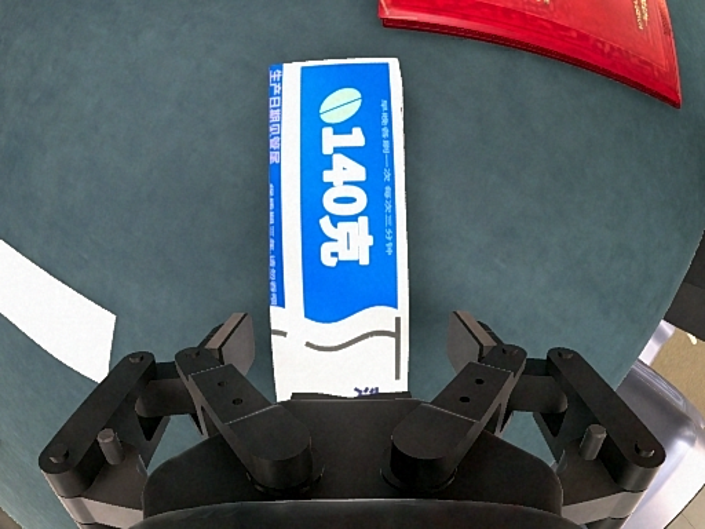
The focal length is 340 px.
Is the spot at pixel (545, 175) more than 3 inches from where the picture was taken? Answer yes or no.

yes

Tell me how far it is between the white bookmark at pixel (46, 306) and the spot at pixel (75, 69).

6.5 inches

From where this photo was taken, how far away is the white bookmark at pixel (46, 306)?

7.0 inches

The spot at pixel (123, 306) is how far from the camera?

7.1 inches

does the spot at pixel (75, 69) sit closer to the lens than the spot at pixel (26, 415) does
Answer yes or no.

yes

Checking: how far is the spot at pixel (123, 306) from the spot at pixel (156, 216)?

2.5 inches

